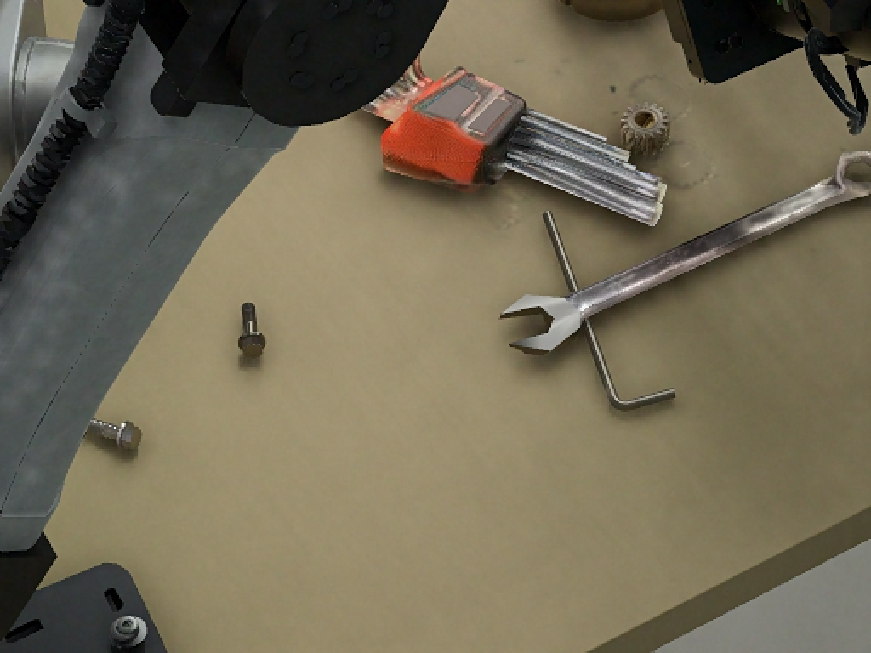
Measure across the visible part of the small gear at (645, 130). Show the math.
Physical span ~ 2.3 cm
Edges: (645, 102), (645, 156)
Span in the image = 156 - 102 = 54 px
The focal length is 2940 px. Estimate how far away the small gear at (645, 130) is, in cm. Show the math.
Distance from the camera = focal length * physical span / span in the image = 2940 * 2.3 / 54 = 125.2 cm
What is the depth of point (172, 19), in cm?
88.1
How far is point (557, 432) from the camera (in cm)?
115.4
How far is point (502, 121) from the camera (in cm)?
121.4
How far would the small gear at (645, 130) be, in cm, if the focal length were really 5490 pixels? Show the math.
Distance from the camera = focal length * physical span / span in the image = 5490 * 2.3 / 54 = 233.8 cm
